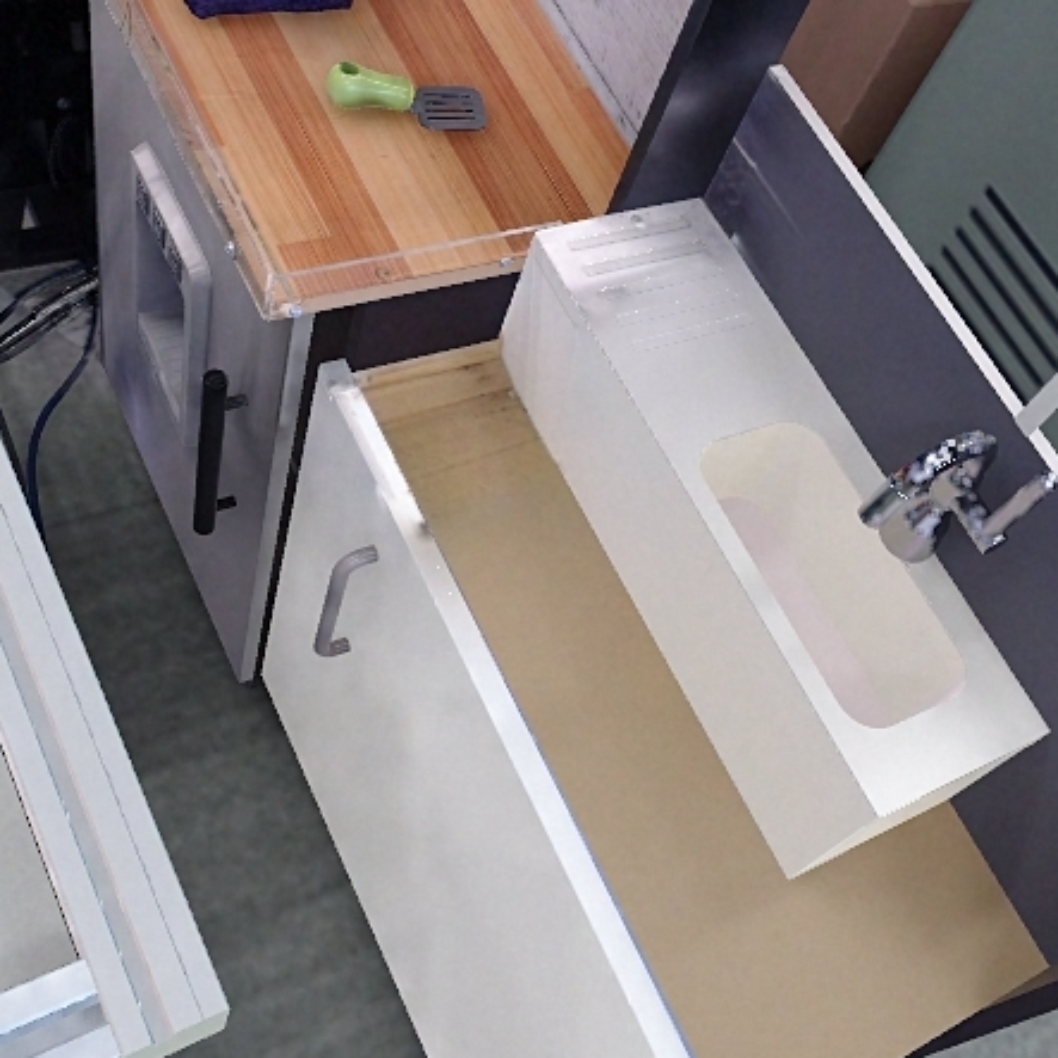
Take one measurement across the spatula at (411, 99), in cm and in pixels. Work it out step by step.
True size ≈ 9.0 cm
Edges: (327, 82), (484, 114)
Apparent size = √((484 - 327)² + (114 - 82)²) = 160 px
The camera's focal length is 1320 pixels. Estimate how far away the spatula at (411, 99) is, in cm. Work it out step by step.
Depth = focal length · true size / apparent size = 1320 · 9.0 / 160 = 74.2 cm
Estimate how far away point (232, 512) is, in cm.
92.0
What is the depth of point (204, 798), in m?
1.045
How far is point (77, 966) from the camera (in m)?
0.485
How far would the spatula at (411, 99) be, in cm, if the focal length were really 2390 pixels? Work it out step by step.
Depth = focal length · true size / apparent size = 2390 · 9.0 / 160 = 134.4 cm
